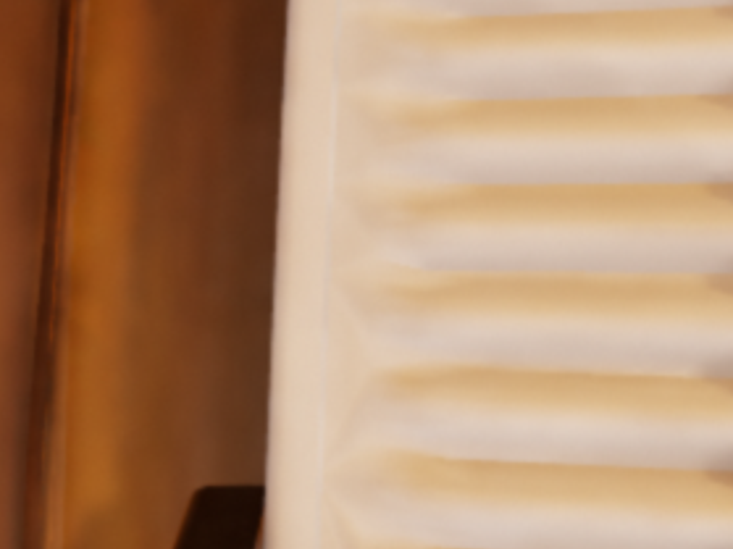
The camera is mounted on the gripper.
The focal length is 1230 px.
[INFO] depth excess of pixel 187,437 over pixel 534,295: 18.3 cm
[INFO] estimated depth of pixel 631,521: 8.6 cm
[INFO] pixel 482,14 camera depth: 9.3 cm
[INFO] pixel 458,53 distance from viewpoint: 9.1 cm
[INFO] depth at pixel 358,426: 9.3 cm
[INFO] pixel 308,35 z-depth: 9.4 cm
